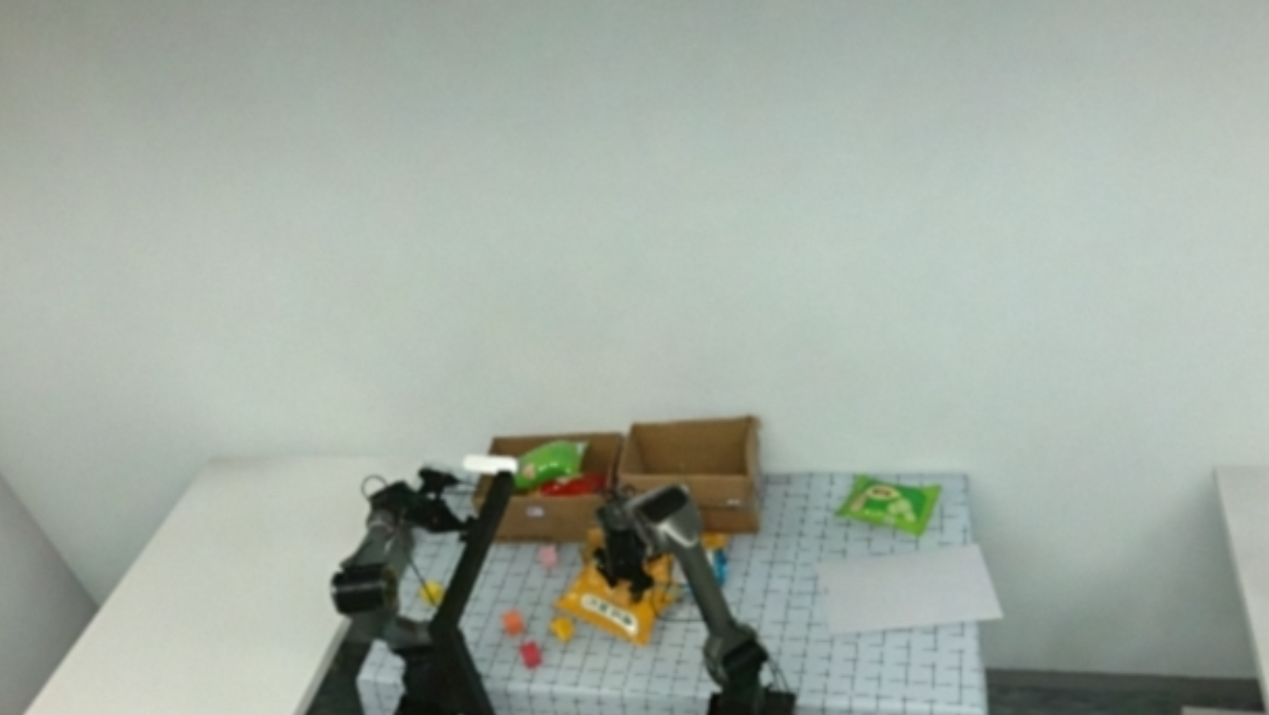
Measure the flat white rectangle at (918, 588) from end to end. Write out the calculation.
True size ≈ 33.1 cm
Edge pixels: (822, 600), (990, 580)
Size in pixels = √((990 − 822)² + (600 − 580)²) = 169 px
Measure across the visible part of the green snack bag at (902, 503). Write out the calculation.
True size ≈ 17.6 cm
Edge pixels: (851, 491), (932, 511)
Size in pixels = √((932 − 851)² + (511 − 491)²) = 83 px
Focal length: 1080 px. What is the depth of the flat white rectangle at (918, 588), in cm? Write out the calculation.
Distance from the camera = focal length × true size / size in pixels = 1080 × 33.1 / 169 = 211.5 cm
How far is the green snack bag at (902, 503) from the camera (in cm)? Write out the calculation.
Distance from the camera = focal length × true size / size in pixels = 1080 × 17.6 / 83 = 229.0 cm
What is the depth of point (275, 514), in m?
2.58
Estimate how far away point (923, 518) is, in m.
2.25
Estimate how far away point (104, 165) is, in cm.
224.5
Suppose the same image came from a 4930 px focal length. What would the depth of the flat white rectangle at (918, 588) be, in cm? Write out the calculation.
Distance from the camera = focal length × true size / size in pixels = 4930 × 33.1 / 169 = 965.6 cm
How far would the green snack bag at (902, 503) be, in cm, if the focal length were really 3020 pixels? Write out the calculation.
Distance from the camera = focal length × true size / size in pixels = 3020 × 17.6 / 83 = 640.4 cm
